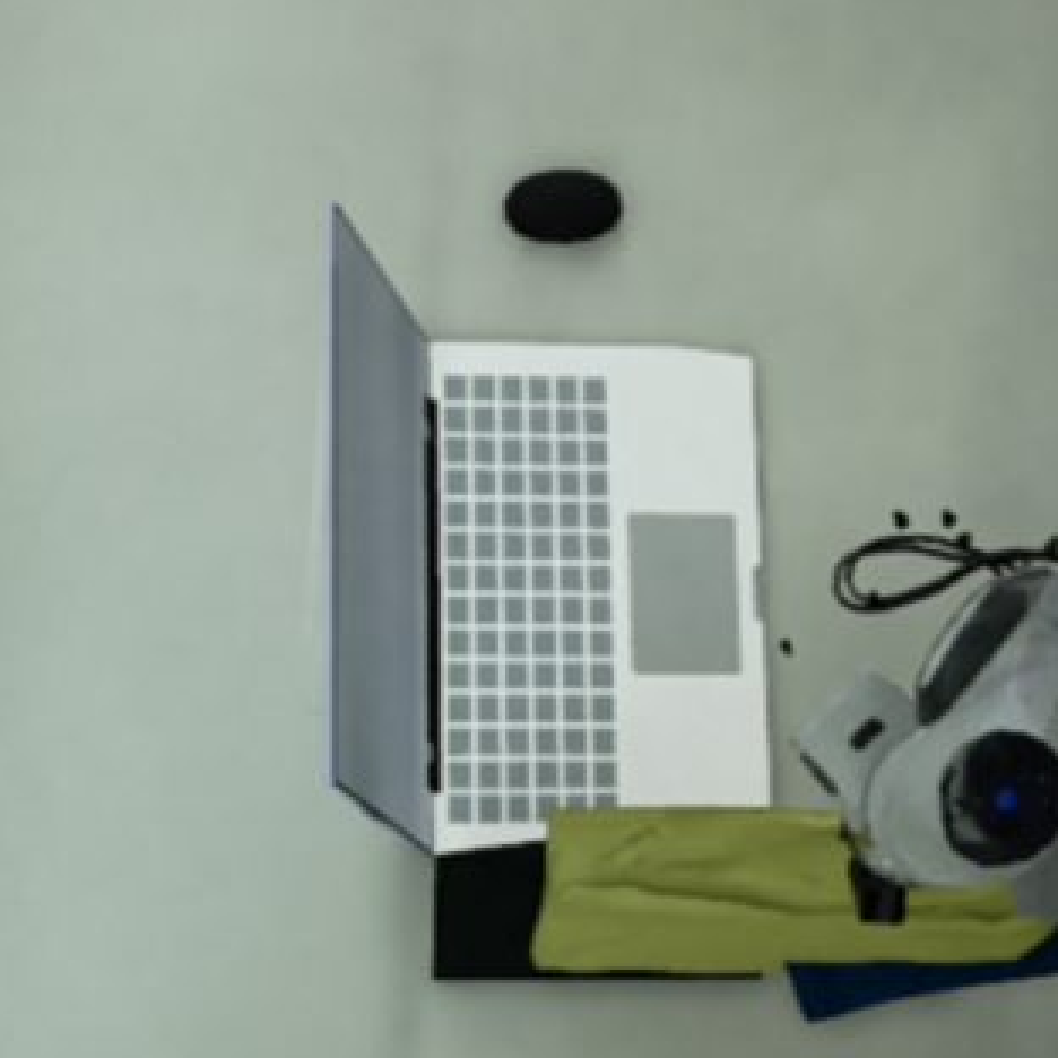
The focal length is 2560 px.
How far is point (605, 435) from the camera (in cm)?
190.8
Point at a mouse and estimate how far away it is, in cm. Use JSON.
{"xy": [551, 205], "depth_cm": 193.2}
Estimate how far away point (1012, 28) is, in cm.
206.8
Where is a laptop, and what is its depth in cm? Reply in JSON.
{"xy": [503, 608], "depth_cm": 186.1}
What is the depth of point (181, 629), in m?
1.836
